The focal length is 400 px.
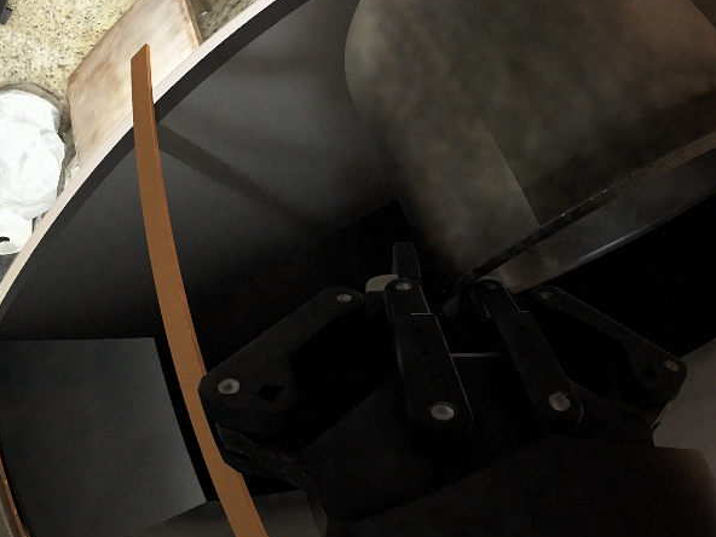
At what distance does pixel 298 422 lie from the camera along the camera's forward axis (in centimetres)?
8.5

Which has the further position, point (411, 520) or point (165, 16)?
point (165, 16)

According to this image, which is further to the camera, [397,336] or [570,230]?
[570,230]

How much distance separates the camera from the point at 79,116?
0.670 m

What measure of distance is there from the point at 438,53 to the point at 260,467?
133 millimetres

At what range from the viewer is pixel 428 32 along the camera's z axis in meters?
0.120

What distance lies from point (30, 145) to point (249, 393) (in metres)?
0.924

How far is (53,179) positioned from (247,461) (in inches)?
37.19

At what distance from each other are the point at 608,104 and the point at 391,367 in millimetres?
93

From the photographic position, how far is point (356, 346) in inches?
4.85

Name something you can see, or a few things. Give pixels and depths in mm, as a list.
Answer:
- white plastic bag (29, 179): 643 mm

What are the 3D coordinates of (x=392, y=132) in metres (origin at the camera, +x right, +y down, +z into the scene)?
(0.013, -0.053, 0.151)

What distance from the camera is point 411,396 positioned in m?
0.078

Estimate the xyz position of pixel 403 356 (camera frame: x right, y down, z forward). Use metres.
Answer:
(0.010, 0.020, 0.089)

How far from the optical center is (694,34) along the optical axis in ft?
0.256

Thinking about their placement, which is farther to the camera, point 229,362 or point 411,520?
point 229,362

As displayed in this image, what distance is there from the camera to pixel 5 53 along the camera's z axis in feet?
1.757

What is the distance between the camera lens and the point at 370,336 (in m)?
0.124
